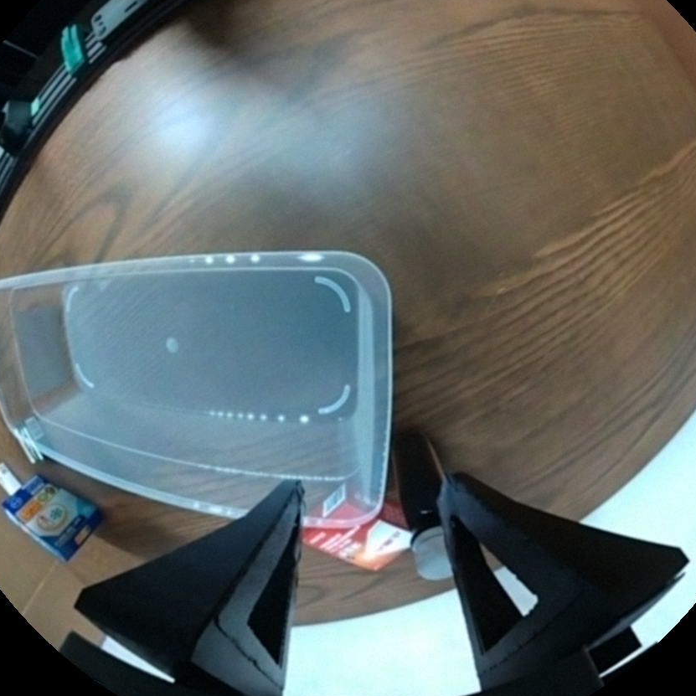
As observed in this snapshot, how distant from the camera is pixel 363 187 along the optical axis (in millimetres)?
185

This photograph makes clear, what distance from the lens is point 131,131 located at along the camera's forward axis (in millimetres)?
169

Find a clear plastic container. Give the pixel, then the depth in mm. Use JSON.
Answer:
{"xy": [229, 335], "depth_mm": 214}

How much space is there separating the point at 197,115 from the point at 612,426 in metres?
0.486

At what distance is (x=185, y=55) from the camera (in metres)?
0.148

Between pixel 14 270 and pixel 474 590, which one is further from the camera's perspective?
pixel 14 270

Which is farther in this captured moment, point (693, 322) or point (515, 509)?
point (693, 322)

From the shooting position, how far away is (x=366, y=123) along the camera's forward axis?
0.171 meters

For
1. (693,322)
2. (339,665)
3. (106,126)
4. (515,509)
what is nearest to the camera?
(515,509)

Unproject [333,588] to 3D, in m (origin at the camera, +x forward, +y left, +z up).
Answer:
(0.309, 0.019, -0.307)

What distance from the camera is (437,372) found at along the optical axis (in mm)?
220

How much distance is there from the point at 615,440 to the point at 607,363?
0.108 m

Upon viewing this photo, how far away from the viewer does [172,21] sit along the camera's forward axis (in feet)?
0.434

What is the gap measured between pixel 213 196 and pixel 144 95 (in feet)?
0.448

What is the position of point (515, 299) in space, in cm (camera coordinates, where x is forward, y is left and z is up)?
(20.3, -12.4, 3.4)

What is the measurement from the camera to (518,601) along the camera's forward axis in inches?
9.51

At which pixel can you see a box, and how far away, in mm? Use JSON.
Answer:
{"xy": [64, 507], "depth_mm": 271}

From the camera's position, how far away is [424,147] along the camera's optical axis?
6.86 inches

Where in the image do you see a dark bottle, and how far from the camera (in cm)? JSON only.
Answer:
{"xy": [420, 515], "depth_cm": 16.0}

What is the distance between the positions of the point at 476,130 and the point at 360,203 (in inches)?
4.15
